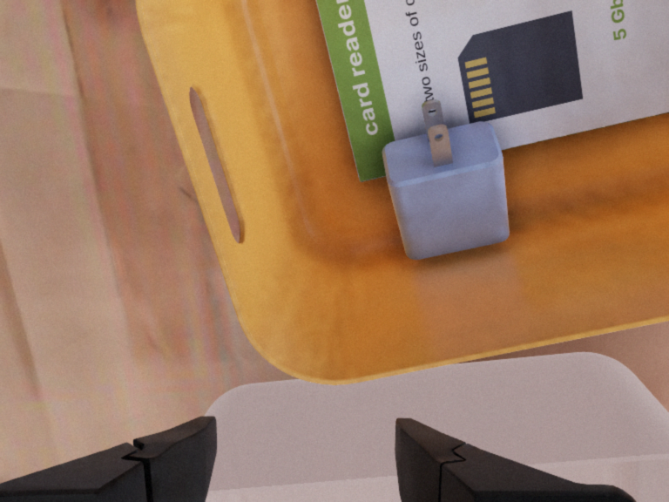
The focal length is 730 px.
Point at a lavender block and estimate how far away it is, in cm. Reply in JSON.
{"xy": [460, 184], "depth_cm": 23.8}
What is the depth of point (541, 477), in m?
0.129
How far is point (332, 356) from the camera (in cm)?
22.6
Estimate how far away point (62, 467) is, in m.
0.135
